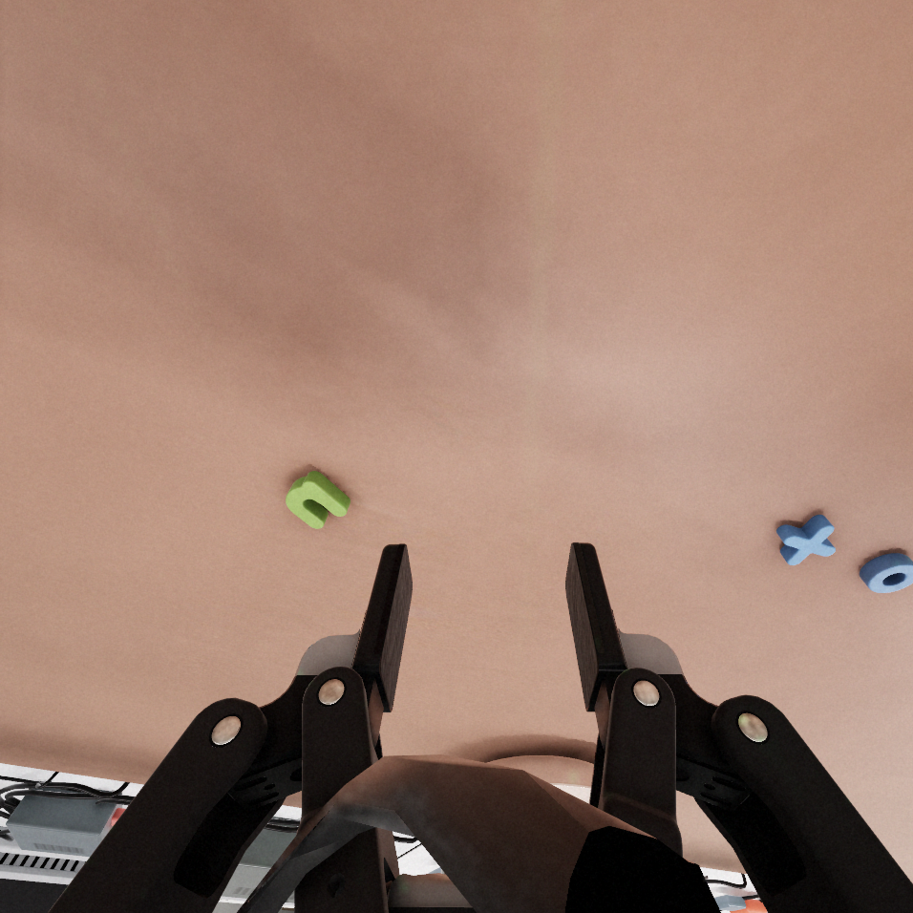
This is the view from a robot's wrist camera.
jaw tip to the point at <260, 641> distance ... 0.248 meters
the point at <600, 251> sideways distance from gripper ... right 0.038 meters
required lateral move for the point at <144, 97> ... left
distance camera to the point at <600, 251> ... 0.149 meters
